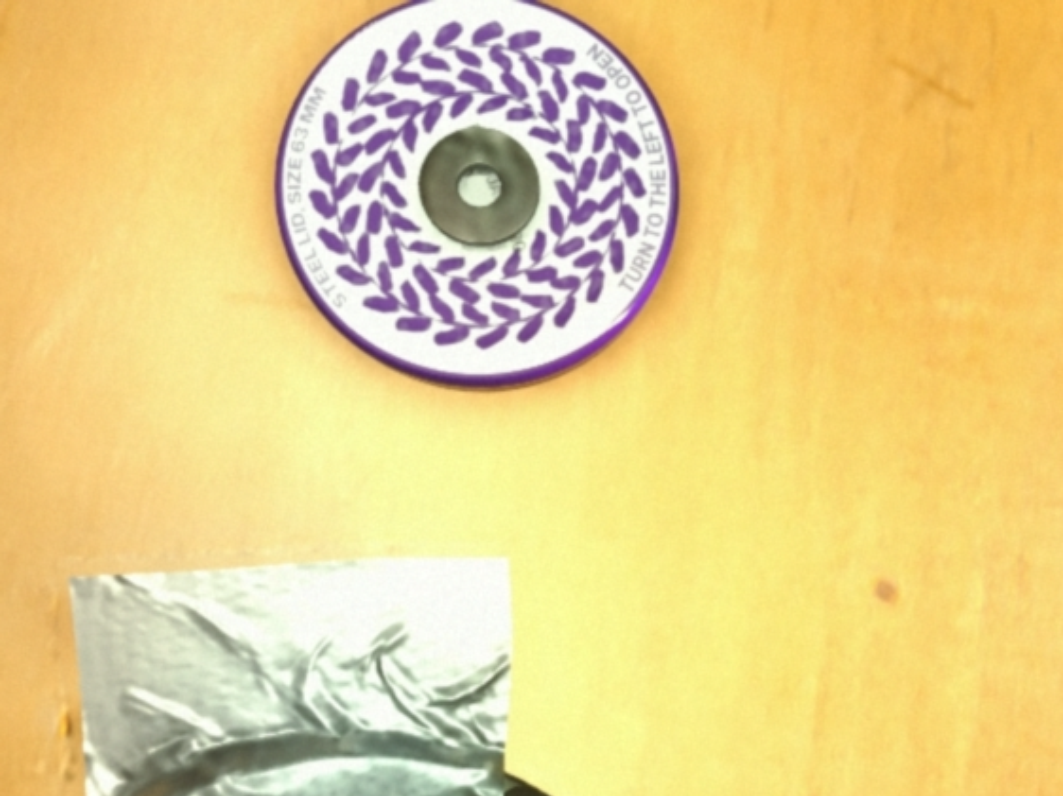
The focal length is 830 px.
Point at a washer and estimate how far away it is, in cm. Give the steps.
Position in the image: (439, 190)
Edge pixels: (418, 187), (540, 187)
Size in pixels = 540 − 418 = 122 px
Physical size ≈ 1.9 cm
Distance = focal length × physical size / size in pixels = 830 × 1.9 / 122 = 12.9 cm
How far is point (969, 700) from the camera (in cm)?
14.4
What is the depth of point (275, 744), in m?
0.134
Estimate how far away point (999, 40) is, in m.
0.151
